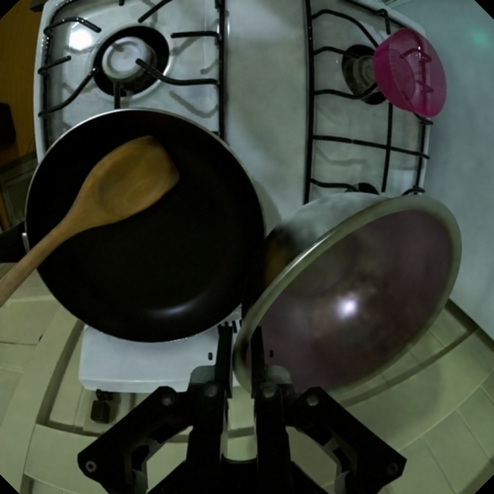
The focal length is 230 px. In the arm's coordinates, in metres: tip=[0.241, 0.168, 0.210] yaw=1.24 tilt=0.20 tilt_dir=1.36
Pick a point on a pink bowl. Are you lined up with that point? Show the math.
Pink bowl: at (411, 88)
Spot straight below the gripper: (218, 234)
Gap right in the picture ≈ 0.270 m
Gap up in the picture ≈ 0.211 m
Picture right, in the arm's axes = (cos(yaw), sin(yaw)) = (cos(1.24), sin(1.24)) = (0.325, 0.946)
Picture up, in the arm's axes = (-sin(yaw), cos(yaw)) = (-0.946, 0.325)
Move = gap right · picture right + gap up · picture up = 0.270 · (0.325, 0.946) + 0.211 · (-0.946, 0.325) = (-0.112, 0.324) m
Target = tip + move = (0.241, 0.168) + (-0.112, 0.324) = (0.129, 0.492) m
Length of the move = √((-0.112)² + 0.324²) = 0.343 m
Lined up (within 0.02 m)? 0.343 ≥ 0.02, so no
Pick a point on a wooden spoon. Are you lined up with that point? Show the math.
Wooden spoon: at (128, 177)
Spot straight below the gripper: (218, 234)
Gap right in the picture ≈ -0.089 m
Gap up in the picture ≈ 0.075 m
Picture right, in the arm's axes = (cos(yaw), sin(yaw)) = (cos(1.24), sin(1.24)) = (0.325, 0.946)
Picture up, in the arm's axes = (-sin(yaw), cos(yaw)) = (-0.946, 0.325)
Move = gap right · picture right + gap up · picture up = -0.089 · (0.325, 0.946) + 0.075 · (-0.946, 0.325) = (-0.100, -0.060) m
Target = tip + move = (0.241, 0.168) + (-0.100, -0.060) = (0.141, 0.108) m
Length of the move = √((-0.100)² + (-0.060)²) = 0.117 m
Lined up (within 0.02 m)? 0.117 ≥ 0.02, so no
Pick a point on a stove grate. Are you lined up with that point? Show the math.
Stove grate: at (325, 184)
Spot straight below the gripper: (218, 234)
Gap right in the picture ≈ 0.130 m
Gap up in the picture ≈ 0.055 m
Picture right, in the arm's axes = (cos(yaw), sin(yaw)) = (cos(1.24), sin(1.24)) = (0.325, 0.946)
Picture up, in the arm's axes = (-sin(yaw), cos(yaw)) = (-0.946, 0.325)
Move = gap right · picture right + gap up · picture up = 0.130 · (0.325, 0.946) + 0.055 · (-0.946, 0.325) = (-0.010, 0.141) m
Target = tip + move = (0.241, 0.168) + (-0.010, 0.141) = (0.231, 0.309) m
Length of the move = √((-0.010)² + 0.141²) = 0.141 m
Lined up (within 0.02 m)? 0.141 ≥ 0.02, so no
